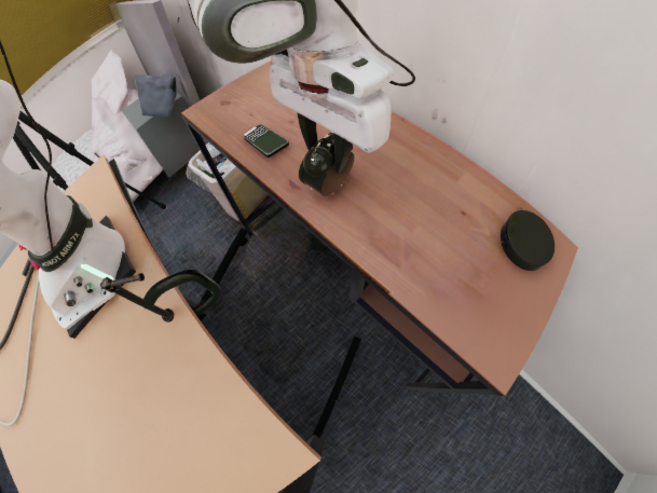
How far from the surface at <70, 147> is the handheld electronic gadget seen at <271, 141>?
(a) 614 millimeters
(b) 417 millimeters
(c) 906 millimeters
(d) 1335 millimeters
c
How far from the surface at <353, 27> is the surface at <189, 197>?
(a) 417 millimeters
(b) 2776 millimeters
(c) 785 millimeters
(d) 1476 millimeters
d
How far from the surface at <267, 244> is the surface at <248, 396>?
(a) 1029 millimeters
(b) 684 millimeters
a
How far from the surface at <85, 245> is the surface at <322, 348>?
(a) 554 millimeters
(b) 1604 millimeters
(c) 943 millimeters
c
